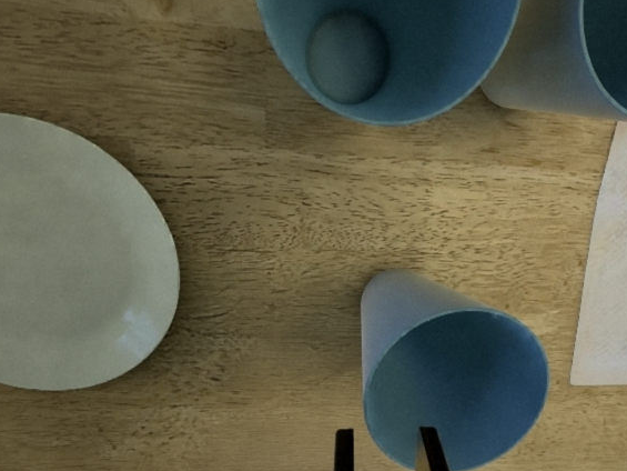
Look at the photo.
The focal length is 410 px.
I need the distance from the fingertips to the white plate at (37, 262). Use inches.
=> 9.9
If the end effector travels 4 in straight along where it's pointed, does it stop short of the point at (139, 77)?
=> yes
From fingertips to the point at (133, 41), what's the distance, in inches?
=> 10.1
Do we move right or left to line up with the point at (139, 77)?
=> left
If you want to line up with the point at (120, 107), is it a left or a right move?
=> left
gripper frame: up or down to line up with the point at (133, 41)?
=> up
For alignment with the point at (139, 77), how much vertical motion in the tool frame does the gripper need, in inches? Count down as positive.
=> -5.5
